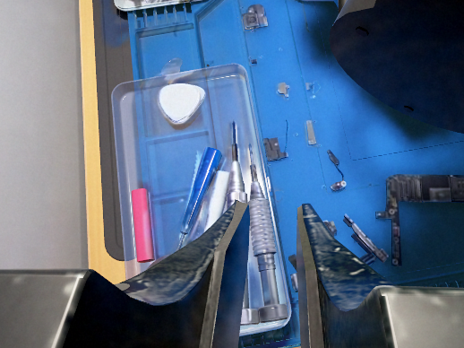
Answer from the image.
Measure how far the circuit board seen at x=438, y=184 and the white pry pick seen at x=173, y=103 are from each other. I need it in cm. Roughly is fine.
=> Approx. 19 cm.
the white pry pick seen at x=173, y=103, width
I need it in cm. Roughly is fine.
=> Approx. 3 cm.
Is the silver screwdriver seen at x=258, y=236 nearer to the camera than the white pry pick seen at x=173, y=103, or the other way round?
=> The silver screwdriver.
